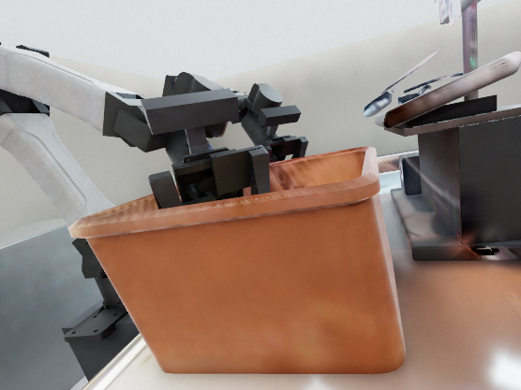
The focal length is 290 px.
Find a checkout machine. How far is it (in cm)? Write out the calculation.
Position in the image: (506, 180)
Edges: (481, 114), (494, 260)
Size in the image = √((494 − 481)² + (260 − 114)²) = 147 px
Actual size ≈ 19.8 cm
Depth = focal length × actual size / size in the image = 290 × 19.8 / 147 = 39.1 cm
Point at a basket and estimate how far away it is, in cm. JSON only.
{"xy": [300, 267], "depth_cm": 24.7}
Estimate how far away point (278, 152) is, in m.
0.677
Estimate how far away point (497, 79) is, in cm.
34.4
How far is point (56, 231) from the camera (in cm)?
157.1
